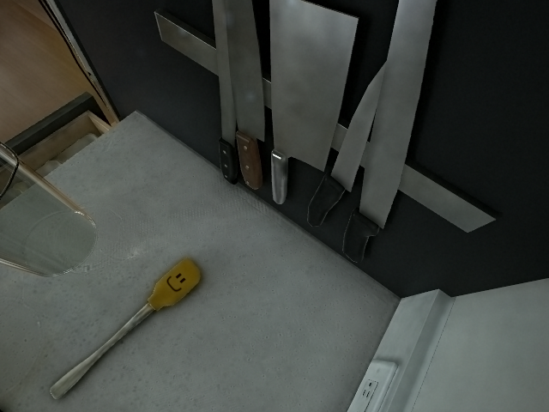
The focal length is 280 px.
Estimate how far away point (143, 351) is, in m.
0.41
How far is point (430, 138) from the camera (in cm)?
23.4
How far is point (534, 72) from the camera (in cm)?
16.4
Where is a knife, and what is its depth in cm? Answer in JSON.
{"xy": [228, 119], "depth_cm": 37.4}
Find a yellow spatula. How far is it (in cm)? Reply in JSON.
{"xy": [184, 279], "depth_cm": 43.9}
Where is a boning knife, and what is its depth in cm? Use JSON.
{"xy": [352, 140], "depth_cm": 26.9}
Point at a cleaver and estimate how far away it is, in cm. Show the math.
Position in the image: (299, 106)
Edges: (314, 3), (316, 168)
Apparent size = √((316 - 314)² + (168 - 3)²) = 165 px
Physical size ≈ 16.4 cm
Depth = focal length × physical size / apparent size = 280 × 16.4 / 165 = 27.8 cm
